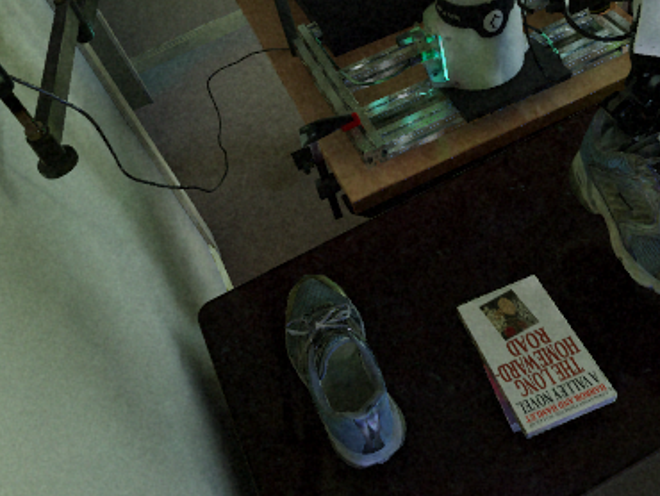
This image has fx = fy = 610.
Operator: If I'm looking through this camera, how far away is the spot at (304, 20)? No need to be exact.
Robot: 133 cm
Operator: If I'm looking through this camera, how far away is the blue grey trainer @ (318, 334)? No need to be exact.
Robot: 71 cm
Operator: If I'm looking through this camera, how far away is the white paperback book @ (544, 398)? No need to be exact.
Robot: 63 cm
